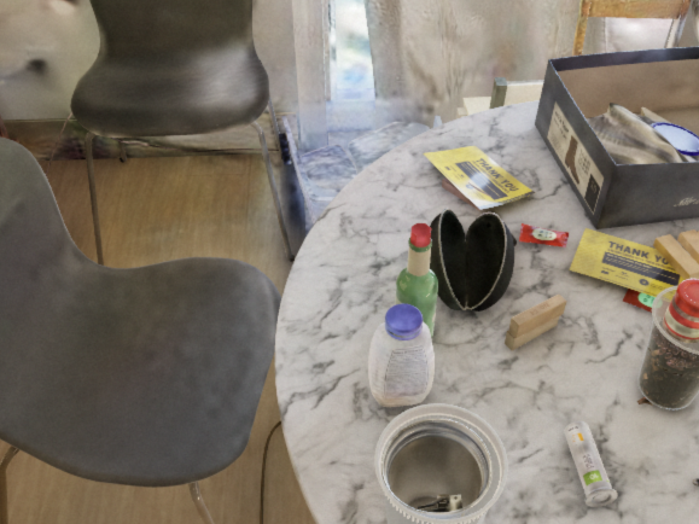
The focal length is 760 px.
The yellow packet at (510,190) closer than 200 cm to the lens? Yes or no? yes
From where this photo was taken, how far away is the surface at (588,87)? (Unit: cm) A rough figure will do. roughly 122 cm
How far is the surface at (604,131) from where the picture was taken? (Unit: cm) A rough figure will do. roughly 112 cm
